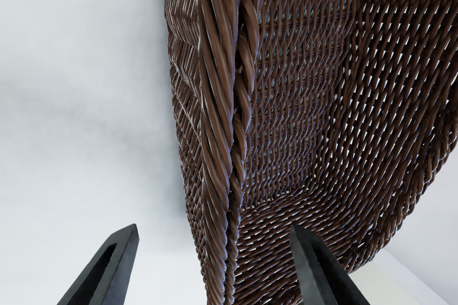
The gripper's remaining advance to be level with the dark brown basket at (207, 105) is 10 mm.
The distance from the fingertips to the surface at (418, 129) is 191 mm.
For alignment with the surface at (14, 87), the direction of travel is left.
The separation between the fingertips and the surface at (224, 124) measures 43 mm.
